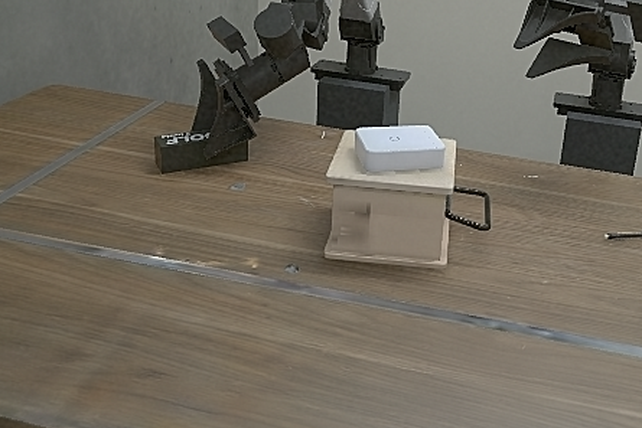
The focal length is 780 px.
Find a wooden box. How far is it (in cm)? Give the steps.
Location: (403, 234)
Endpoints: (333, 194), (445, 204)
Size in the image = sqrt((445 - 333)^2 + (204 - 194)^2) = 112 px
Real size: about 13.3 cm
Depth = focal length * real size / size in the image = 780 * 13.3 / 112 = 92.6 cm
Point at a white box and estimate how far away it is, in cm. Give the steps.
Location: (375, 144)
Endpoints: (355, 150), (445, 146)
Size in the image = sqrt((445 - 355)^2 + (150 - 146)^2) = 90 px
Real size: about 11.2 cm
Depth = focal length * real size / size in the image = 780 * 11.2 / 90 = 97.1 cm
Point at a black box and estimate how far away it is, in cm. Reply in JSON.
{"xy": [169, 157], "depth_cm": 112.1}
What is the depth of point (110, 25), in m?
1.589
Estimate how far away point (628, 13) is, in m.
1.098
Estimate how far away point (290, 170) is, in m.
1.169
